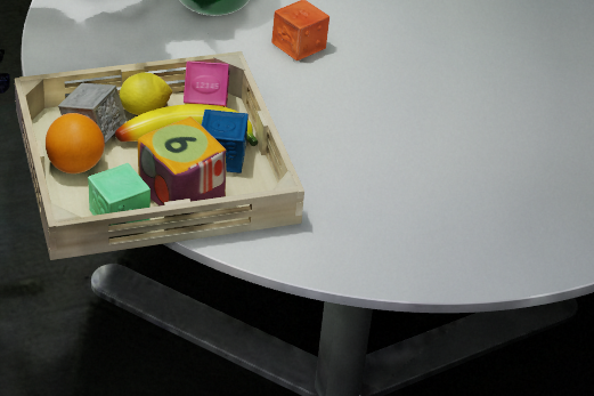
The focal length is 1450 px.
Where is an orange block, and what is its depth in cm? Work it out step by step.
Location: (289, 33)
Edge pixels: (272, 27), (328, 32)
Size in pixels = √((328 - 272)² + (32 - 27)²) = 56 px
Physical size ≈ 7.6 cm
Depth = focal length · physical size / size in pixels = 1450 · 7.6 / 56 = 196.8 cm
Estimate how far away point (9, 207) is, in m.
2.827
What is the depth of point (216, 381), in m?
2.479
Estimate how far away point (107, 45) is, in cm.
200.1
